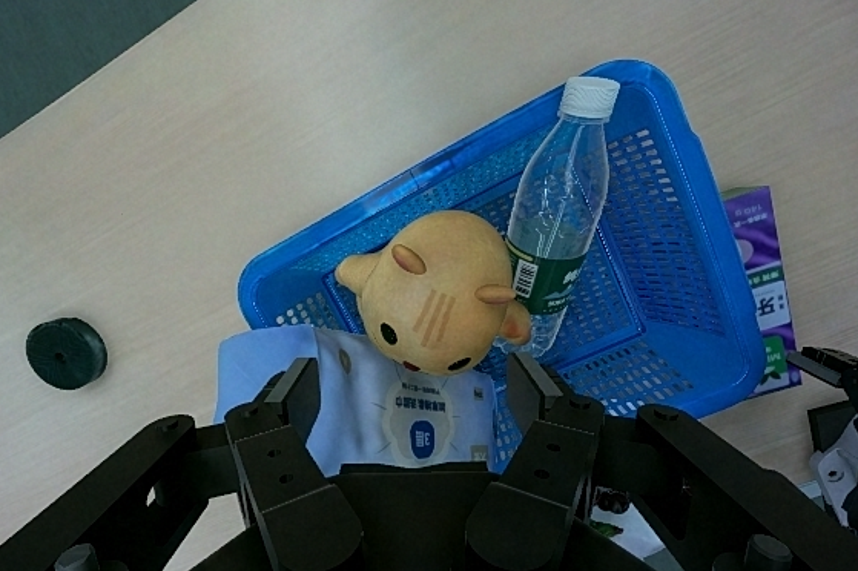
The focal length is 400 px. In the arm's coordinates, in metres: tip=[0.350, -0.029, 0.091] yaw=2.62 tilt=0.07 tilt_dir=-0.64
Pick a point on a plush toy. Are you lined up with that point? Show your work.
Plush toy: pixel (448, 316)
Spot straight below the gripper: (420, 324)
Error right in the image ≈ 0.015 m
Error up in the image ≈ 0.004 m
Image right, in the arm's axes = (cos(yaw), sin(yaw)) = (cos(2.62), sin(2.62)) = (-0.867, 0.498)
Image up, in the arm's axes = (-sin(yaw), cos(yaw)) = (-0.498, -0.867)
Move = error right * image right + error up * image up = 0.015 * (-0.867, 0.498) + 0.004 * (-0.498, -0.867) = (-0.015, 0.004) m
Target = tip + move = (0.350, -0.029) + (-0.015, 0.004) = (0.335, -0.025) m
Length of the move = sqrt((-0.015)^2 + 0.004^2) = 0.016 m
Lined up (within 0.02 m)? 0.016 < 0.02, so yes
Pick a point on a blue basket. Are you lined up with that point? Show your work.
Blue basket: pixel (651, 108)
Spot straight below the gripper: (420, 324)
Error right in the image ≈ 0.154 m
Error up in the image ≈ 0.120 m
Image right, in the arm's axes = (cos(yaw), sin(yaw)) = (cos(2.62), sin(2.62)) = (-0.867, 0.498)
Image up, in the arm's axes = (-sin(yaw), cos(yaw)) = (-0.498, -0.867)
Move = error right * image right + error up * image up = 0.154 * (-0.867, 0.498) + 0.120 * (-0.498, -0.867) = (-0.193, -0.027) m
Target = tip + move = (0.350, -0.029) + (-0.193, -0.027) = (0.157, -0.056) m
Length of the move = sqrt((-0.193)^2 + (-0.027)^2) = 0.195 m
Lined up (within 0.02 m)? 0.195 >= 0.02, so no
